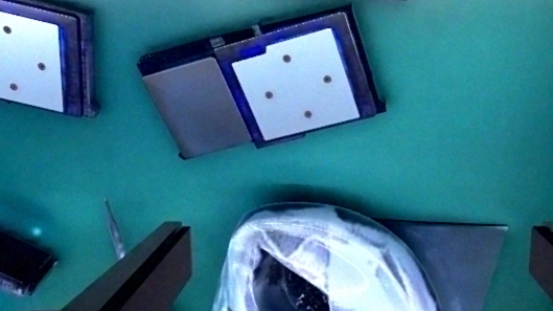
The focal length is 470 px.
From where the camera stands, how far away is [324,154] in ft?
0.914

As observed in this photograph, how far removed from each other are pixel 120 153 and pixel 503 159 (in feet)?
0.754

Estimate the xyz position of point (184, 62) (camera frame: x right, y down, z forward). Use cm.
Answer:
(-4.7, -4.9, 25.4)

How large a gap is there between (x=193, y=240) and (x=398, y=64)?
18.3cm

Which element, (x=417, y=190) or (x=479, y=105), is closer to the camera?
(x=479, y=105)

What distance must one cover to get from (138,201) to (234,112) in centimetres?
10.6

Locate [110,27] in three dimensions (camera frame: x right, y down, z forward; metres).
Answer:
(-0.087, -0.069, 0.263)

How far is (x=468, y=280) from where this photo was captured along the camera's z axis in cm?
30.4

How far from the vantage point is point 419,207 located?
28.5cm

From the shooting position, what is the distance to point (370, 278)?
26.8cm

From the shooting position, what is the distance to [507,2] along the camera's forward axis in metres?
0.213

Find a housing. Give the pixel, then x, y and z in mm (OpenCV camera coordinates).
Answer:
(308,62), at (17, -47, 236)

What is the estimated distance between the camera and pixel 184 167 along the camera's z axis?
11.92 inches

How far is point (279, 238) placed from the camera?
0.273 m

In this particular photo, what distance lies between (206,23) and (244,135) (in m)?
0.063

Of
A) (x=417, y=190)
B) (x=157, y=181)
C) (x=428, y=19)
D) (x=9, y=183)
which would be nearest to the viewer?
(x=428, y=19)

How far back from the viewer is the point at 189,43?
0.250 metres
